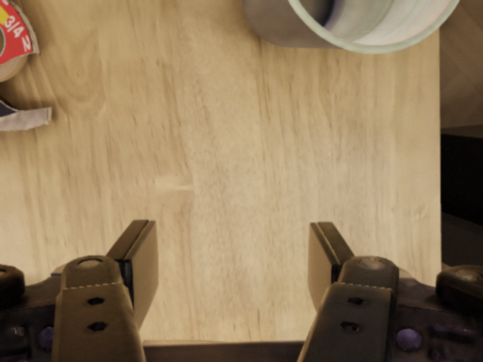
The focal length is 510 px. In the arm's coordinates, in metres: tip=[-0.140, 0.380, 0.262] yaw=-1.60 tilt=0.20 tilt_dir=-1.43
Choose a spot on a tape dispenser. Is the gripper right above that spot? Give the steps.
Tape dispenser: pixel (15, 44)
Spot straight below the gripper: (180, 165)
Error right in the image ≈ -0.096 m
Error up in the image ≈ 0.077 m
Image right, in the arm's axes = (cos(yaw), sin(yaw)) = (cos(-1.60), sin(-1.60)) = (-0.029, -1.000)
Image up, in the arm's axes = (-sin(yaw), cos(yaw)) = (1.000, -0.029)
Move = error right × image right + error up × image up = -0.096 × (-0.029, -1.000) + 0.077 × (1.000, -0.029) = (0.080, 0.094) m
Target = tip + move = (-0.140, 0.380) + (0.080, 0.094) = (-0.060, 0.474) m
Distance to move = √(0.080² + 0.094²) = 0.123 m
Lined up (within 0.02 m)? 0.123 ≥ 0.02, so no
